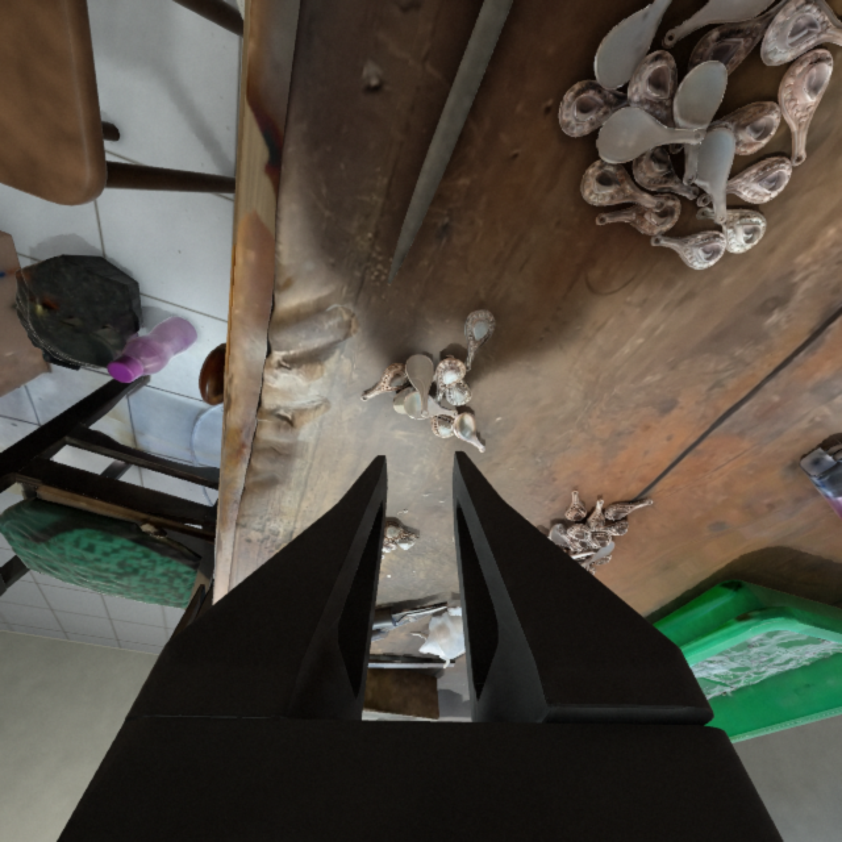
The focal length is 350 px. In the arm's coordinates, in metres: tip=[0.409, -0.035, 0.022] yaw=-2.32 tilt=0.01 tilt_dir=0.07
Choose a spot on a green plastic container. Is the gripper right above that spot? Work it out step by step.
Green plastic container: pixel (697, 629)
Going straight down, the gripper lands at: (421, 413)
Gap right in the picture ≈ 0.174 m
Gap up in the picture ≈ -0.148 m
Picture right, in the arm's axes = (cos(yaw), sin(yaw)) = (cos(-2.32), sin(-2.32)) = (-0.681, -0.732)
Picture up, in the arm's axes = (-sin(yaw), cos(yaw)) = (0.732, -0.681)
Move = gap right * picture right + gap up * picture up = 0.174 * (-0.681, -0.732) + (-0.148) * (0.732, -0.681) = (-0.227, -0.027) m
Goal = tip + move = (0.409, -0.035) + (-0.227, -0.027) = (0.182, -0.062) m
Length of the move = sqrt((-0.227)^2 + (-0.027)^2) = 0.229 m
Lined up (within 0.02 m)? 0.229 >= 0.02, so no
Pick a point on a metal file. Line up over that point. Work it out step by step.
Metal file: pixel (455, 117)
Going straight down, the gripper lands at: (421, 413)
Gap right in the picture ≈ 0.008 m
Gap up in the picture ≈ 0.092 m
Picture right, in the arm's axes = (cos(yaw), sin(yaw)) = (cos(-2.32), sin(-2.32)) = (-0.681, -0.732)
Picture up, in the arm's axes = (-sin(yaw), cos(yaw)) = (0.732, -0.681)
Move = gap right * picture right + gap up * picture up = 0.008 * (-0.681, -0.732) + 0.092 * (0.732, -0.681) = (0.062, -0.069) m
Goal = tip + move = (0.409, -0.035) + (0.062, -0.069) = (0.471, -0.104) m
Length of the move = sqrt(0.062^2 + (-0.069)^2) = 0.093 m
Lined up to begin with (within 0.02 m)? 0.093 >= 0.02, so no
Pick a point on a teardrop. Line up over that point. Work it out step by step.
Teardrop: pixel (793, 84)
Going straight down, the gripper lands at: (421, 413)
Gap right in the picture ≈ 0.088 m
Gap up in the picture ≈ 0.099 m
Picture right, in the arm's axes = (cos(yaw), sin(yaw)) = (cos(-2.32), sin(-2.32)) = (-0.681, -0.732)
Picture up, in the arm's axes = (-sin(yaw), cos(yaw)) = (0.732, -0.681)
Move = gap right * picture right + gap up * picture up = 0.088 * (-0.681, -0.732) + 0.099 * (0.732, -0.681) = (0.013, -0.132) m
Goal = tip + move = (0.409, -0.035) + (0.013, -0.132) = (0.422, -0.167) m
Length of the move = sqrt(0.013^2 + (-0.132)^2) = 0.133 m
Lined up to begin with (within 0.02 m)? 0.133 >= 0.02, so no
